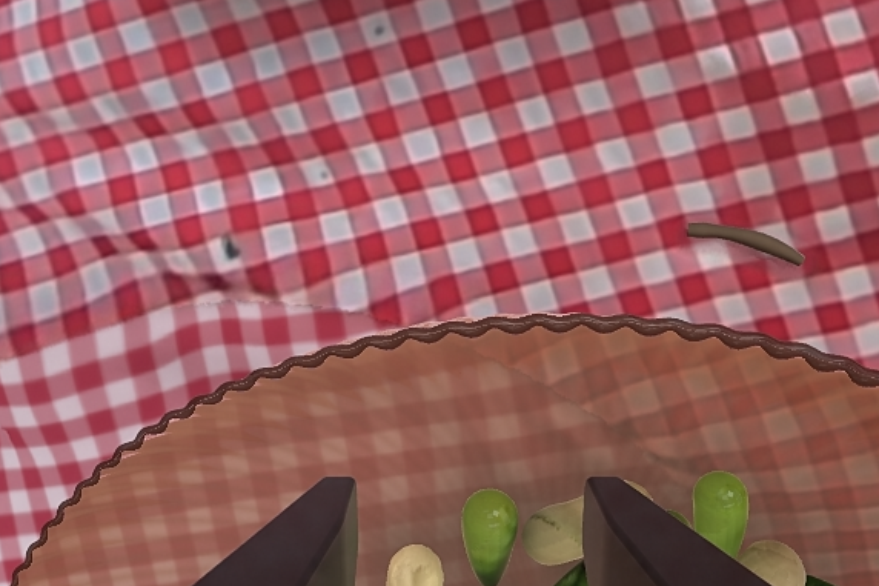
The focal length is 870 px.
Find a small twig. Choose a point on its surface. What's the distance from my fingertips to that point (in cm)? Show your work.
Where the fingertips would meet: pixel (470, 514), depth ~ 11.2 cm
Small twig: pixel (739, 234), depth ~ 21.7 cm
Forward = object depth - fingertip depth = 21.7 - 11.2 = 10.5 cm
Right of the fingertips ~ 7.1 cm
Down from the fingertips ~ -4.0 cm
Straight-line distance = sqrt(forward**2 + right**2 + down**2) = sqrt(10.5**2 + 7.1**2 + (-4.0)**2) = 13.3 cm
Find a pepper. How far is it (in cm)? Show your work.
Location: (497, 509)
Edges: (464, 539), (516, 539)
Size in pixels = 516 - 464 = 52 px
Real size ~ 1.3 cm
Depth = focal length * real size / size in pixels = 870 * 1.3 / 52 = 21.8 cm
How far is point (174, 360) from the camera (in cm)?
25.0
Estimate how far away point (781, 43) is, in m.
0.207
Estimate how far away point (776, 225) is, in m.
0.217
